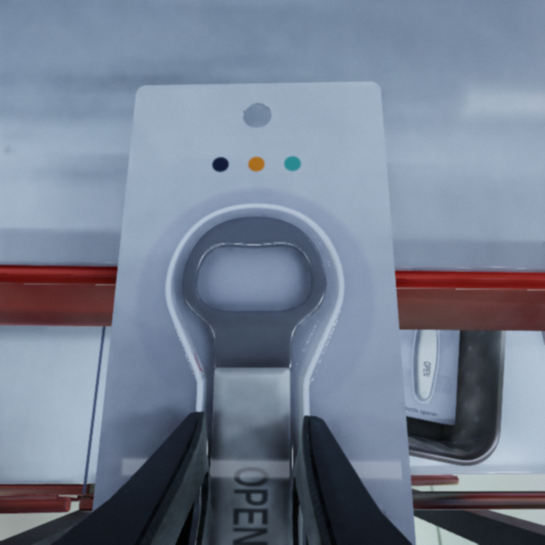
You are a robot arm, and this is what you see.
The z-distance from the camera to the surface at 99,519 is 0.06 metres.
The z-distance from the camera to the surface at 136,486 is 0.07 metres.
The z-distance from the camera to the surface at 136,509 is 0.06 metres.
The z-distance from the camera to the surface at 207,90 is 0.14 metres.
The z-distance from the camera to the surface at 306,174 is 0.13 metres.
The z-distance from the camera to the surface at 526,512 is 1.14 metres.
